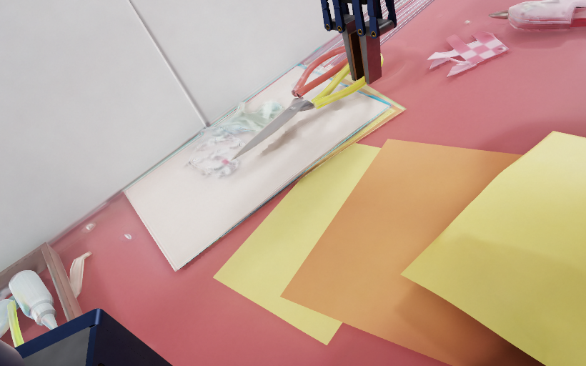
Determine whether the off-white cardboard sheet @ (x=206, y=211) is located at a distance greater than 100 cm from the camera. No.
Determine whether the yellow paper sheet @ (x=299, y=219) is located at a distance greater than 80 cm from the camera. No.
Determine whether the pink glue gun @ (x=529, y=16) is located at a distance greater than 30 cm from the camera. Yes.
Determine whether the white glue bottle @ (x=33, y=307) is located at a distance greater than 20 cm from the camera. Yes.
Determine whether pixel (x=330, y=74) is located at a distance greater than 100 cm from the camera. No.
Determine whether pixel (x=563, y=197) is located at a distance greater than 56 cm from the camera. No.
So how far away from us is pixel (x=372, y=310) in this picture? 37.4 cm.
